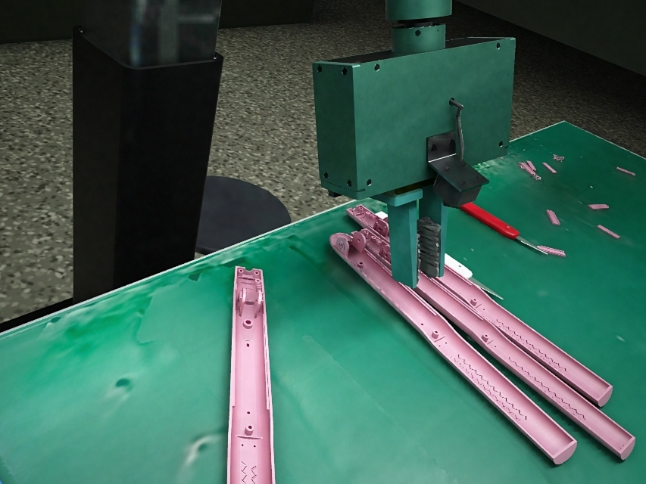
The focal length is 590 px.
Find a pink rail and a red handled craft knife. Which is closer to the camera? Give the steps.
Pink rail: pixel (421, 317), depth ≈ 51.3 cm
Red handled craft knife: pixel (476, 214), depth ≈ 67.8 cm
Comparison: 51.3 < 67.8
Answer: pink rail
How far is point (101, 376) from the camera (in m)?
0.400
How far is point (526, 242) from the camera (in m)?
0.654
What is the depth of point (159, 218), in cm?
80.8
